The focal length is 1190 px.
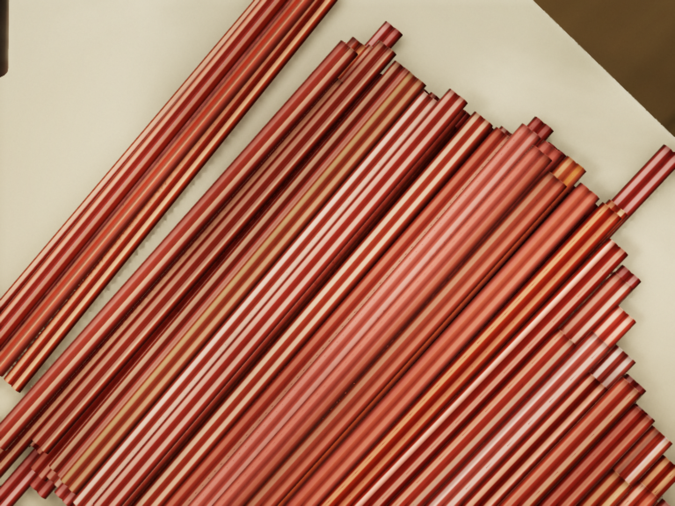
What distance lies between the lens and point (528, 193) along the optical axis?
0.899 ft

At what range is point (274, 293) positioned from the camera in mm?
283

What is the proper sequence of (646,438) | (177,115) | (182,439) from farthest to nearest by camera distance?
(177,115) > (182,439) > (646,438)

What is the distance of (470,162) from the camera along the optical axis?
28.4 centimetres

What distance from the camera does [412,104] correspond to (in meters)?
0.287

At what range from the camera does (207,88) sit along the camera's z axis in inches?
11.95

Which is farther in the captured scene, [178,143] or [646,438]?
[178,143]

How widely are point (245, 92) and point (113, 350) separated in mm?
73

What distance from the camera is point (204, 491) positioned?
280 mm

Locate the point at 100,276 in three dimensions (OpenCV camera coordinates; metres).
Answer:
(-0.060, 0.006, 0.303)

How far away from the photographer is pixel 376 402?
27.6 cm

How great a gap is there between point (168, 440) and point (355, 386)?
4.7cm

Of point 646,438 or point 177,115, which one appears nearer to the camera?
point 646,438

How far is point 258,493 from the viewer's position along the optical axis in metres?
0.274

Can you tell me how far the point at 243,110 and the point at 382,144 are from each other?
4.0 centimetres

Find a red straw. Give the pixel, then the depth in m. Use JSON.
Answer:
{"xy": [606, 414], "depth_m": 0.261}

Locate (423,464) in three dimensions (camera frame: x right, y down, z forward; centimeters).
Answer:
(1.9, 4.8, 27.0)
